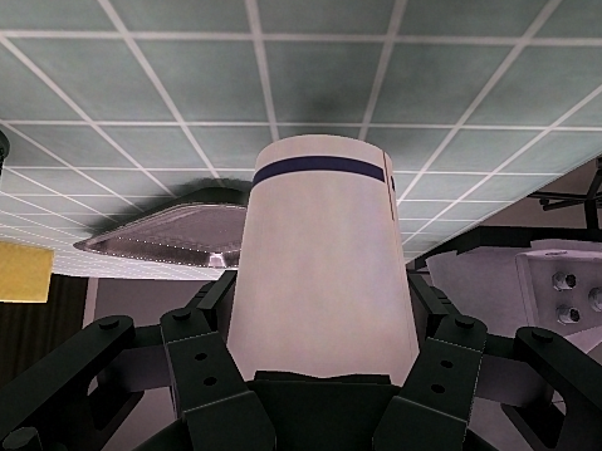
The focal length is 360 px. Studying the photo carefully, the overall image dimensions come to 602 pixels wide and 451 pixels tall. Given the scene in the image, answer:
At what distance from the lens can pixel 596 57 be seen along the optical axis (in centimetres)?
11.3

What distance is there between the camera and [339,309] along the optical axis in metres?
0.098

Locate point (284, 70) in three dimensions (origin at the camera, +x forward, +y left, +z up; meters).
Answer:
(0.125, 0.005, 0.051)

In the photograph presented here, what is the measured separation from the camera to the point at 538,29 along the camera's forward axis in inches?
4.09

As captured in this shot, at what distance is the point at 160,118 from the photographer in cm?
15.4

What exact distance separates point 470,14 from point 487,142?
3.12 inches

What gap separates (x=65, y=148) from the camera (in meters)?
0.183

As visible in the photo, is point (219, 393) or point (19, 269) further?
point (19, 269)

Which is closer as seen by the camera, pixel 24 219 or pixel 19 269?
pixel 24 219

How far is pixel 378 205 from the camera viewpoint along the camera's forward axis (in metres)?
0.115

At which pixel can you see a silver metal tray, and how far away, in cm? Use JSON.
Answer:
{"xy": [156, 231], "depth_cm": 34.7}

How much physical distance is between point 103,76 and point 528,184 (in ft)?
0.722

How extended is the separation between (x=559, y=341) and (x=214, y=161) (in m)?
0.165

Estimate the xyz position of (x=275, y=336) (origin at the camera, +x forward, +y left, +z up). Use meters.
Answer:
(0.101, 0.007, -0.032)

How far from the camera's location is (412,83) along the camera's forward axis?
0.421ft

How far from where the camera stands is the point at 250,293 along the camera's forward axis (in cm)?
11.2

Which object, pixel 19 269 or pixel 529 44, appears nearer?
pixel 529 44

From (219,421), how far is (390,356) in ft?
0.187
